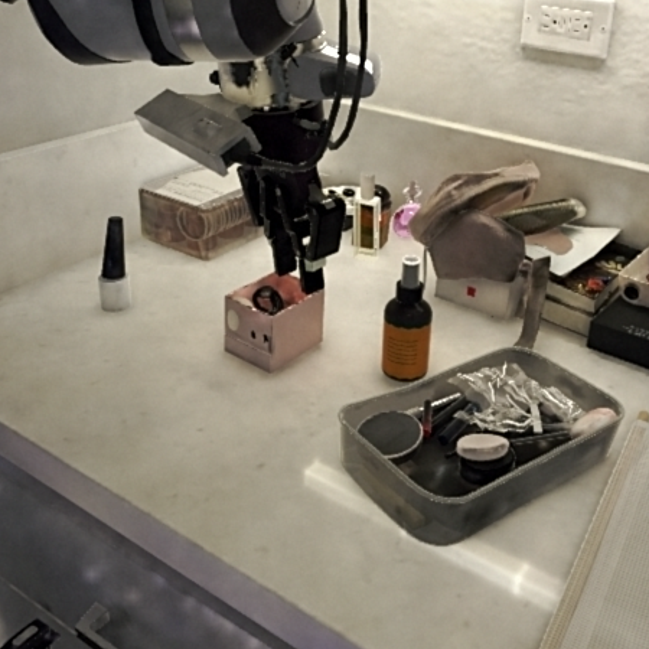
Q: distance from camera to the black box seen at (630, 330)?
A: 841 millimeters
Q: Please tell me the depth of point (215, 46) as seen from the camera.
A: 533 millimeters
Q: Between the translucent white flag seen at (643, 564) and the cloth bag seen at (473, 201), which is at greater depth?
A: The cloth bag
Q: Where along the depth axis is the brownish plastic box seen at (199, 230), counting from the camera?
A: 1031 millimeters
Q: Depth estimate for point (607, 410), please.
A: 697 millimeters
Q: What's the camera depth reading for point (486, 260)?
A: 880 millimeters
